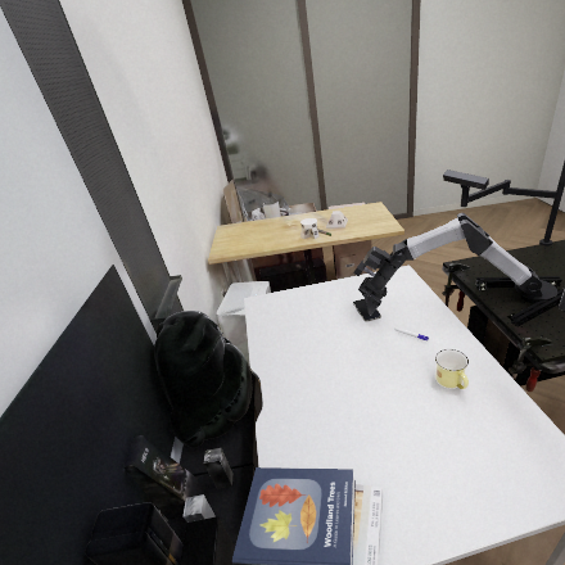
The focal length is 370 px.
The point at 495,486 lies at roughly 77.4 cm from the camera.
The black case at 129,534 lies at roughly 75.6 cm from the camera.
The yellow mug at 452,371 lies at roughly 100.1 cm from the camera.
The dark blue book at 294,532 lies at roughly 72.0 cm from the camera.
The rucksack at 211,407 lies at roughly 124.4 cm from the camera.
